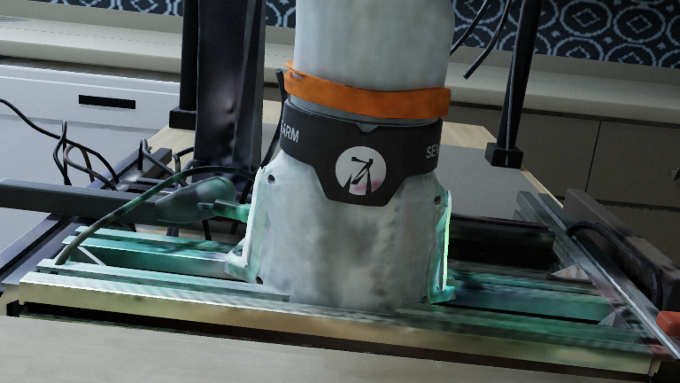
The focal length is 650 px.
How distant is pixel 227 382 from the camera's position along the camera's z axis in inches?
12.97

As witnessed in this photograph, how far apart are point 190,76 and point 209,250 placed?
592mm

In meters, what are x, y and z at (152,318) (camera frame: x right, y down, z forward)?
(-0.129, 0.088, 0.446)

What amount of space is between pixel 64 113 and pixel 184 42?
2.180 ft

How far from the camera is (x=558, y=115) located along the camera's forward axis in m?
1.616

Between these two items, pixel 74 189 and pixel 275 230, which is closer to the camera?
pixel 275 230

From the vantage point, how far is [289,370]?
34.7 cm

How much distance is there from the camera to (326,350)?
14.60 inches

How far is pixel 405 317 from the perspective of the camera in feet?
1.477

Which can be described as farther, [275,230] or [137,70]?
[137,70]

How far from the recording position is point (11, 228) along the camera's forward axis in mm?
1645

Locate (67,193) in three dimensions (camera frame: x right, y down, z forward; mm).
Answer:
(-230, 2, 546)

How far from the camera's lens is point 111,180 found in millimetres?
664

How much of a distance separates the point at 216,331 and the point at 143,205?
0.153 metres

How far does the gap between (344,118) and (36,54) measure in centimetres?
134.5

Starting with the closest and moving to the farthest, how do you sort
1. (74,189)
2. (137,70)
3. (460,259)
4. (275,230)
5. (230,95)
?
(275,230) → (74,189) → (230,95) → (460,259) → (137,70)

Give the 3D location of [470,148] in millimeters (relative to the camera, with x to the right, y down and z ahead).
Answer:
(241, -79, 1194)

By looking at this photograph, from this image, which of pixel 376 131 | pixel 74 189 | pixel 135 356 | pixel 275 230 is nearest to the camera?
pixel 135 356

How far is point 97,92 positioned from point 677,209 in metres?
1.497

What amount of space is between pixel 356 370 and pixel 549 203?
48.8cm

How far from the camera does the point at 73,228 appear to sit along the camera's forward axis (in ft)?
1.750

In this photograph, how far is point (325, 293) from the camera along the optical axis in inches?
17.72

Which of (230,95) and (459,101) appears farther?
(459,101)
